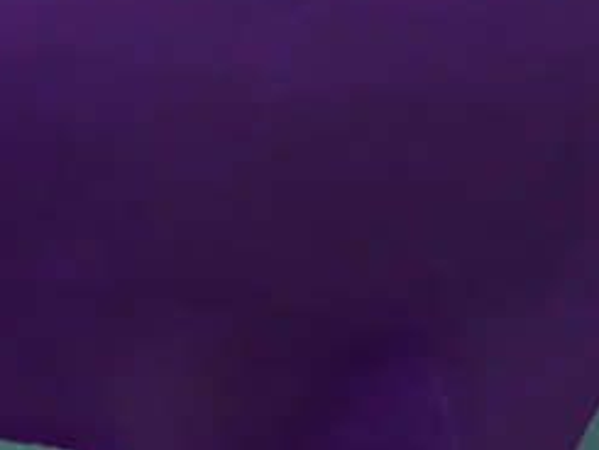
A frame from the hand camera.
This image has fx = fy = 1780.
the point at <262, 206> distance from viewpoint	6 cm
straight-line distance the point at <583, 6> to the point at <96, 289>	2 cm
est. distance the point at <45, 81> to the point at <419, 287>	2 cm
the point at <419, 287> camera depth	7 cm
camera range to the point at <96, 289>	6 cm
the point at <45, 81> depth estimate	6 cm
